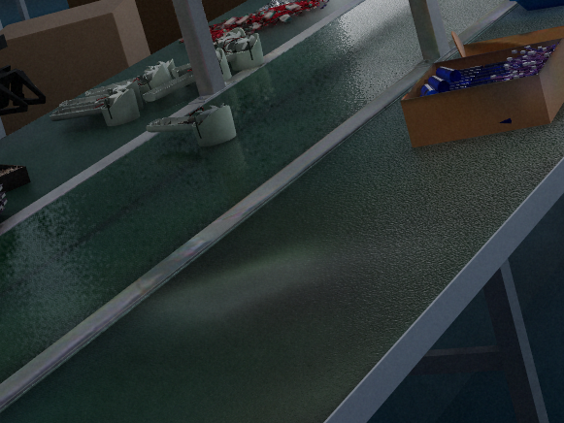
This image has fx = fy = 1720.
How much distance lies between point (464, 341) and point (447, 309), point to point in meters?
About 1.90 m
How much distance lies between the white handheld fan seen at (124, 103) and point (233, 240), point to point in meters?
About 0.92 m
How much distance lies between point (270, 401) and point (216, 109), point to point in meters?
About 1.12 m
